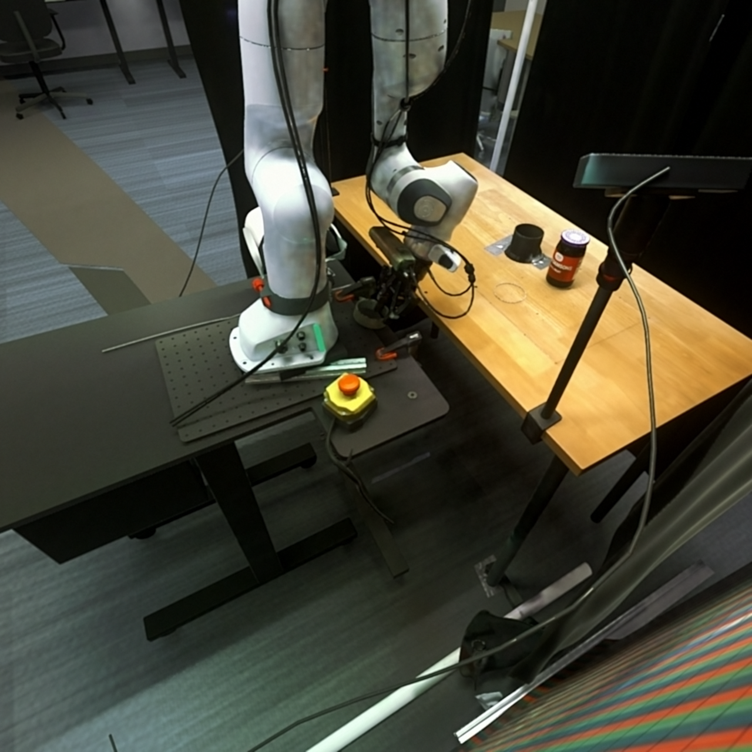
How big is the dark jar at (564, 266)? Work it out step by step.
Real size: about 11.3 cm
Edges: (557, 287), (572, 246)
Size in the image = sqrt((572 - 557)^2 + (287 - 246)^2) = 44 px
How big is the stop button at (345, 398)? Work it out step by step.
Real size: about 10.1 cm
Edges: (329, 385), (369, 417)
Size in the image = sqrt((369 - 329)^2 + (417 - 385)^2) = 51 px
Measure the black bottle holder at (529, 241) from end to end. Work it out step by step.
Real size: about 11.3 cm
Edges: (518, 262), (535, 225)
Size in the image = sqrt((535 - 518)^2 + (262 - 225)^2) = 41 px
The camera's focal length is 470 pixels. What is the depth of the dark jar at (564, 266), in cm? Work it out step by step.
Depth = focal length * real size / size in the image = 470 * 11.3 / 44 = 120.7 cm
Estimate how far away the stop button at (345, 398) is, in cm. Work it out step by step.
Depth = focal length * real size / size in the image = 470 * 10.1 / 51 = 93.1 cm
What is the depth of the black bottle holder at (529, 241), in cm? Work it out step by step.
Depth = focal length * real size / size in the image = 470 * 11.3 / 41 = 129.5 cm
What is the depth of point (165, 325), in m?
1.097
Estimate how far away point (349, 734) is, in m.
1.239
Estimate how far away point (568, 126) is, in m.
1.594
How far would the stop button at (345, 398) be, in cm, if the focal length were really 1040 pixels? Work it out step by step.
Depth = focal length * real size / size in the image = 1040 * 10.1 / 51 = 206.0 cm
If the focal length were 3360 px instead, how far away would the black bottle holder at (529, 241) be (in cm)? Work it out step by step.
Depth = focal length * real size / size in the image = 3360 * 11.3 / 41 = 926.0 cm
